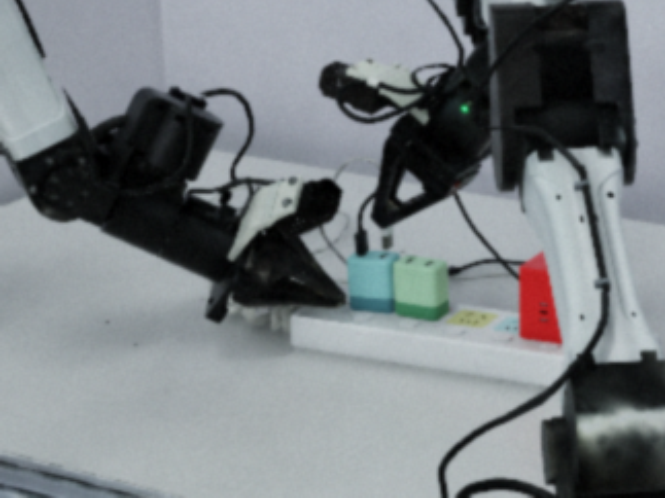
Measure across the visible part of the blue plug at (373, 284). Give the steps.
Real size ~ 5.0 cm
Edge pixels: (373, 251), (373, 312)
Apparent size = 312 - 251 = 61 px
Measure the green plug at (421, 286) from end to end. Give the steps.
Real size ~ 5.0 cm
Edge pixels: (421, 257), (421, 318)
Apparent size = 318 - 257 = 61 px
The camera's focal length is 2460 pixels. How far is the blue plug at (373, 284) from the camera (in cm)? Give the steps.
Distance = focal length * real size / apparent size = 2460 * 5.0 / 61 = 201.6 cm
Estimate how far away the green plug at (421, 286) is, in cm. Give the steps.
Distance = focal length * real size / apparent size = 2460 * 5.0 / 61 = 201.6 cm
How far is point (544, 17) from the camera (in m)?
1.607
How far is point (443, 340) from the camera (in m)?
1.952
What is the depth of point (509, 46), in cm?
159.8
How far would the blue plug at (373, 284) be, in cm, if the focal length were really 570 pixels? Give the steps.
Distance = focal length * real size / apparent size = 570 * 5.0 / 61 = 46.7 cm
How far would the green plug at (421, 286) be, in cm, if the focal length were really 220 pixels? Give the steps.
Distance = focal length * real size / apparent size = 220 * 5.0 / 61 = 18.0 cm
